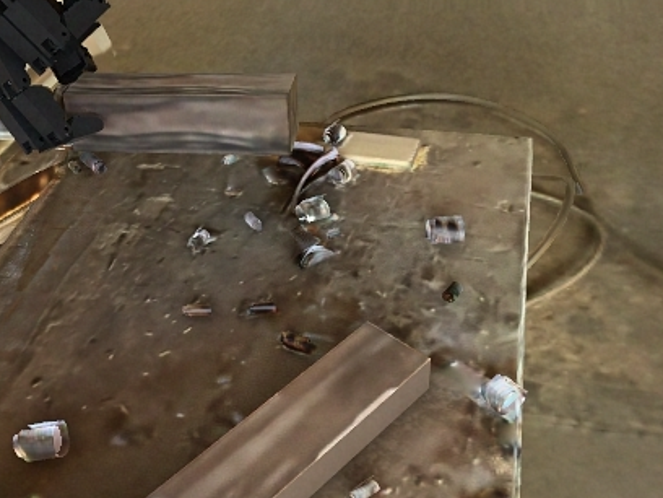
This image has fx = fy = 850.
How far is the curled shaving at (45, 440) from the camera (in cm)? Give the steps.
Actual size ≈ 3.8 cm
Endpoints: (13, 446), (68, 436)
Size in pixels = √((68 − 13)² + (446 − 436)²) = 56 px
Distance from the camera = focal length × actual size ÷ size in pixels = 850 × 3.8 ÷ 56 = 57.7 cm
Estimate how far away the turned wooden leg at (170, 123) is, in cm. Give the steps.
Actual size ≈ 7.5 cm
Endpoints: (170, 73), (170, 152)
Size in pixels = 152 − 73 = 79 px
Distance from the camera = focal length × actual size ÷ size in pixels = 850 × 7.5 ÷ 79 = 80.7 cm
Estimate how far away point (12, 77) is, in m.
0.71
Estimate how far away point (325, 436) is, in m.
0.57
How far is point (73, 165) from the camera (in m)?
0.89
